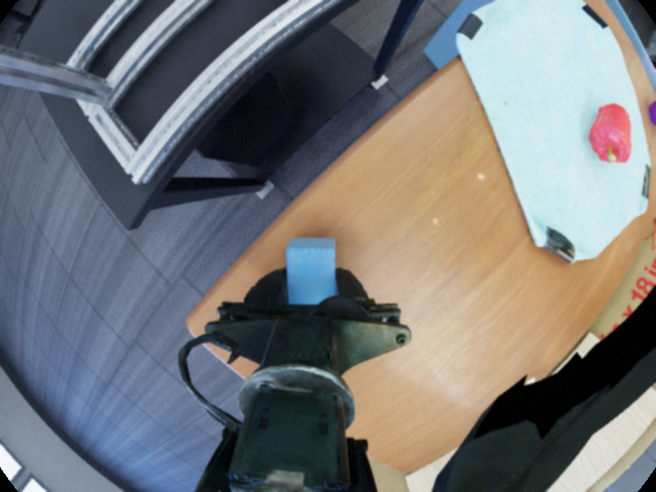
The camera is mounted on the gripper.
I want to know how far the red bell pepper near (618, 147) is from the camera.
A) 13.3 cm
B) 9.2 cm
A
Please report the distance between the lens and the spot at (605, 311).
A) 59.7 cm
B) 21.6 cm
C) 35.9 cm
B
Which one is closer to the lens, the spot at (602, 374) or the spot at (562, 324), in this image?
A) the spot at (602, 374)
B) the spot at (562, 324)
A
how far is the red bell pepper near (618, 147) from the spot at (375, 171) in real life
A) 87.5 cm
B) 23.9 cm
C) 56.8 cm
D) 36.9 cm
B
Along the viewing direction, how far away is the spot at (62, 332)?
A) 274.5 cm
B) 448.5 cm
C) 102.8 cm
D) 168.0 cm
C
